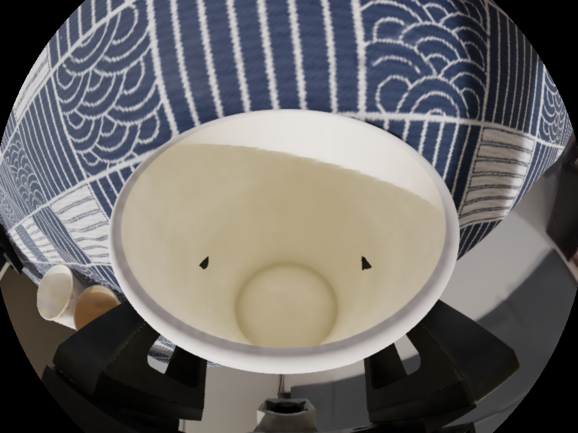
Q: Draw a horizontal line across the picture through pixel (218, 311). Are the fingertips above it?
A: Yes.
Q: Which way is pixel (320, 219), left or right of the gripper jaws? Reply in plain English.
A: With respect to the fingers, pixel (320, 219) is located on the right.
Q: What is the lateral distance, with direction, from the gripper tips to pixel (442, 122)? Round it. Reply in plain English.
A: The lateral offset of pixel (442, 122) from the gripper fingertips is 7 centimeters right.
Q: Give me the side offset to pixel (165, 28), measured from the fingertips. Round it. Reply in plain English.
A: The off-center distance of pixel (165, 28) from the gripper centerline is 5 centimeters left.
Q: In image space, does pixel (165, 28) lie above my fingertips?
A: Yes.
